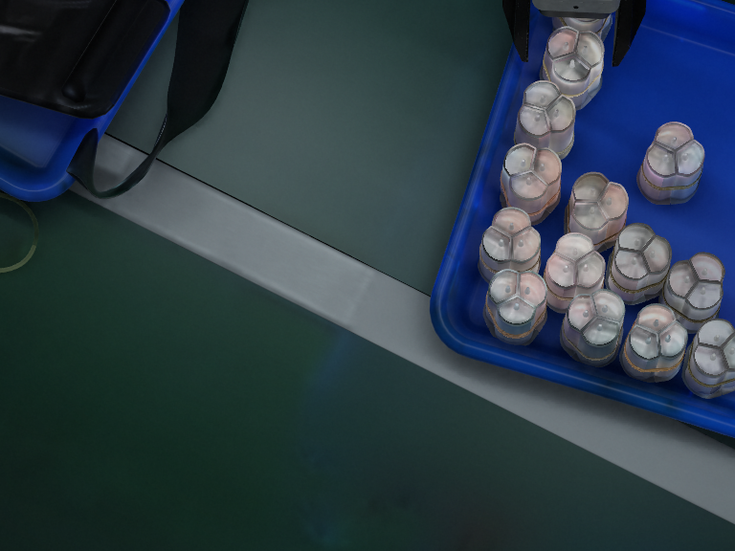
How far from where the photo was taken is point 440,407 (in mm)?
2273

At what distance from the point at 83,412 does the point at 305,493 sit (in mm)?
141

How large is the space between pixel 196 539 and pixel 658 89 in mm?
389

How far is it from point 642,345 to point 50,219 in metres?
0.37

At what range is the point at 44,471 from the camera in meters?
2.27

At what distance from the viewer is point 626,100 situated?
90.66 inches

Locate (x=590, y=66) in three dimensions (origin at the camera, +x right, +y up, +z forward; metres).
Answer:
(0.131, 0.123, 2.241)

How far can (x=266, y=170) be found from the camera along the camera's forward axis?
2.30 meters

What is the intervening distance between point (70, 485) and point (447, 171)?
0.29m

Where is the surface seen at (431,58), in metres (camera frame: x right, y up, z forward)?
(0.039, 0.132, 2.316)

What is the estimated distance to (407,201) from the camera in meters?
2.30

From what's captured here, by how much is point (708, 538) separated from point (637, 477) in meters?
0.06

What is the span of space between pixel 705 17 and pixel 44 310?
434mm

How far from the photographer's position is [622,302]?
87.10 inches

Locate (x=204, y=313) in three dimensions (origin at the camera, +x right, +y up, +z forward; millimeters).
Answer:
(-98, -23, 2286)

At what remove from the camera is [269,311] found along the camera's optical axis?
2.29 m

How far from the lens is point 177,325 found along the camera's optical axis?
2.29 metres

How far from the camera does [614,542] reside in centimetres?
225.5
